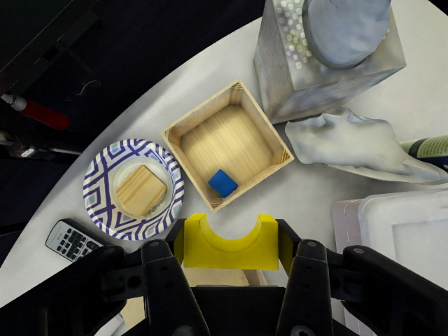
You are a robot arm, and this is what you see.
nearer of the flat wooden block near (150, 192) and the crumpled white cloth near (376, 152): The crumpled white cloth.
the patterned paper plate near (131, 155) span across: 0.149 metres.
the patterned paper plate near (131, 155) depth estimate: 0.315 metres.
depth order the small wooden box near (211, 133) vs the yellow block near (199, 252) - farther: The small wooden box.
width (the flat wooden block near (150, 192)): 0.073 metres.
